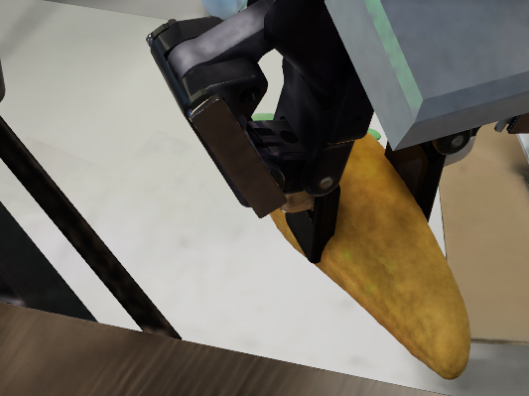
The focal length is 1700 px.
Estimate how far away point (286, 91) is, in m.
0.495
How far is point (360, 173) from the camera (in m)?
0.531
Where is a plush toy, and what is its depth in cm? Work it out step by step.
Location: (424, 296)
Edges: (344, 290), (436, 240)
Apparent span = √((436 − 344)² + (290 − 240)²) = 105 px
Real span ≈ 3.2 cm
Depth = focal length × real span / apparent span = 1700 × 3.2 / 105 = 51.8 cm
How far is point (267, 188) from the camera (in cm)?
47.9
